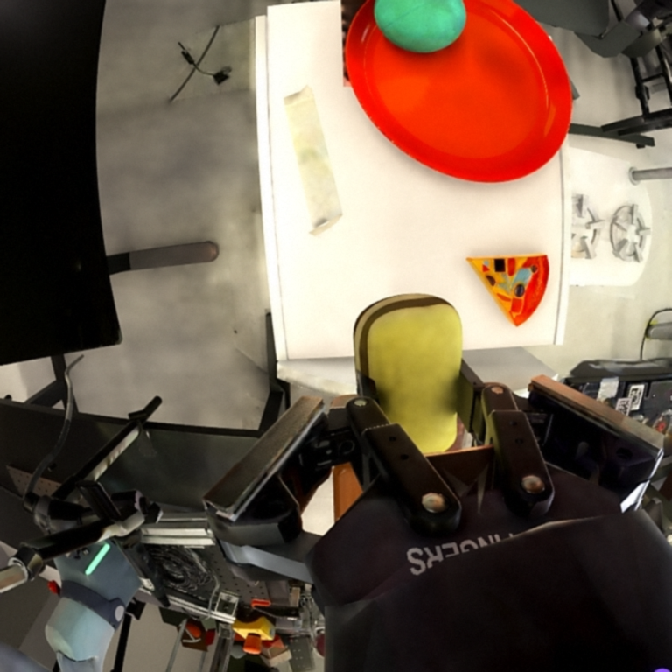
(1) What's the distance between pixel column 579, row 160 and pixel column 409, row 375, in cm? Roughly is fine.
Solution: Around 74 cm, point to point.
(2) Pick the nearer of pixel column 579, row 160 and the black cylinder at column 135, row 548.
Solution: Should be the black cylinder at column 135, row 548.
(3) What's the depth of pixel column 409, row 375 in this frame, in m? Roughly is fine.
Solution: Estimated at 0.14 m.
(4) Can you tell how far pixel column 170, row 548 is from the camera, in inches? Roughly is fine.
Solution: It's 19 in away.
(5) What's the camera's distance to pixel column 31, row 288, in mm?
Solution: Maybe 387 mm.
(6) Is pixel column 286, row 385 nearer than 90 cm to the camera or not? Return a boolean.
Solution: False
